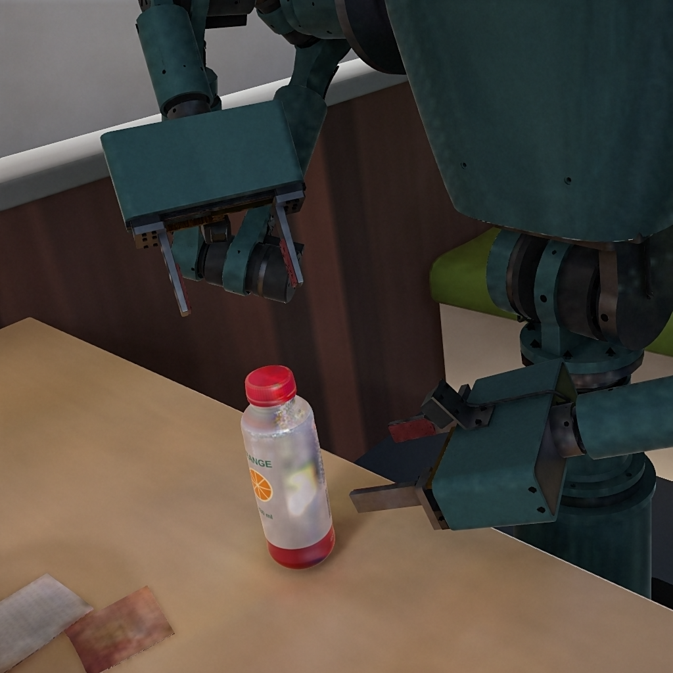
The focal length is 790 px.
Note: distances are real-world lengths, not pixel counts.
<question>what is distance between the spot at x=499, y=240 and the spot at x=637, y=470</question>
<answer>11.4 inches</answer>
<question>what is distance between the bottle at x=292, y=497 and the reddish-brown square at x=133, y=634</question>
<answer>6.9 inches</answer>
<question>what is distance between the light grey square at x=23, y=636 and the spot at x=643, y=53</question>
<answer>26.5 inches</answer>
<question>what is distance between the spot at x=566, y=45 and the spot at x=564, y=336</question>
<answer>11.8 inches</answer>
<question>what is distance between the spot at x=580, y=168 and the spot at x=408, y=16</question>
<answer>8.2 inches</answer>
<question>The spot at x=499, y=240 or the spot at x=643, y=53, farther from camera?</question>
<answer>the spot at x=499, y=240</answer>
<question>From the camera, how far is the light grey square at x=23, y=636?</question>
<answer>26.4 inches</answer>
